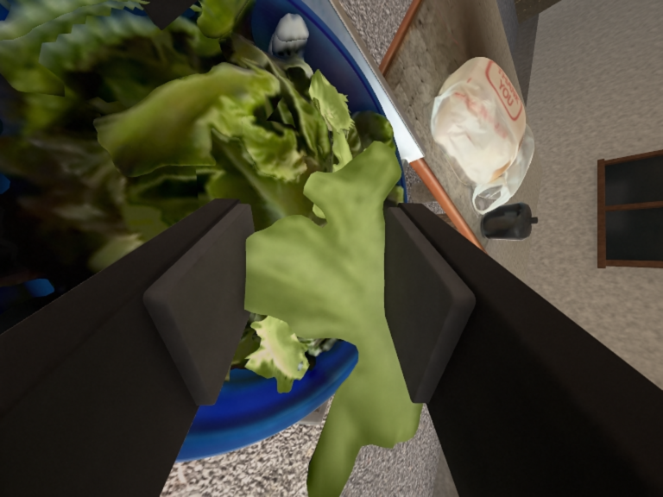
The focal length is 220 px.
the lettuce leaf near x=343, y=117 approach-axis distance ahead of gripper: 164 mm
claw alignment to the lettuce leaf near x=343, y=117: right 17 mm and up 35 mm
